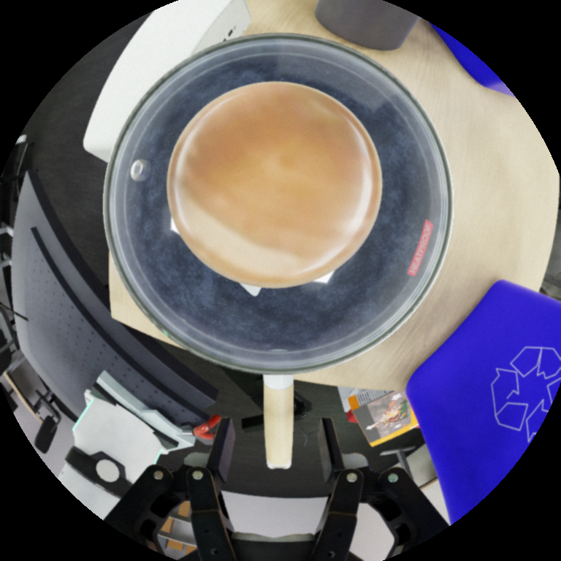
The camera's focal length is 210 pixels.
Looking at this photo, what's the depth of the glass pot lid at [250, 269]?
about 3.1 cm

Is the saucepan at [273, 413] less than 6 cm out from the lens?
no

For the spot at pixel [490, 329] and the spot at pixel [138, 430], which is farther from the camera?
the spot at pixel [138, 430]

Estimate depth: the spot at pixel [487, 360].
about 12.8 cm

